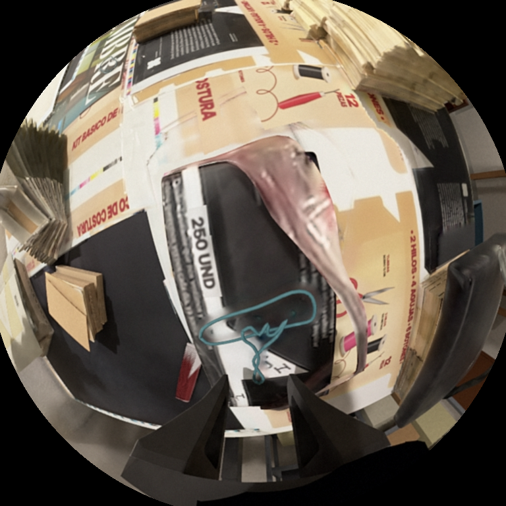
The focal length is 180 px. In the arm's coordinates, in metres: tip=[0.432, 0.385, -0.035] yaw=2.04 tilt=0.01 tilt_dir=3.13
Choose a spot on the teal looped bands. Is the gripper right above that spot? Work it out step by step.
Teal looped bands: pixel (279, 330)
Going straight down, the gripper lands at: (257, 362)
Gap right in the picture ≈ 0.014 m
Gap up in the picture ≈ 0.029 m
Picture right, in the arm's axes = (cos(yaw), sin(yaw)) = (cos(2.04), sin(2.04)) = (-0.452, 0.892)
Picture up, in the arm's axes = (-sin(yaw), cos(yaw)) = (-0.892, -0.452)
Move = gap right × picture right + gap up × picture up = 0.014 × (-0.452, 0.892) + 0.029 × (-0.892, -0.452) = (-0.032, -0.001) m
New position = tip + move = (0.432, 0.385) + (-0.032, -0.001) = (0.400, 0.384) m
Length of the move = √((-0.032)² + (-0.001)²) = 0.032 m
Lined up (within 0.02 m)? 0.032 ≥ 0.02, so no
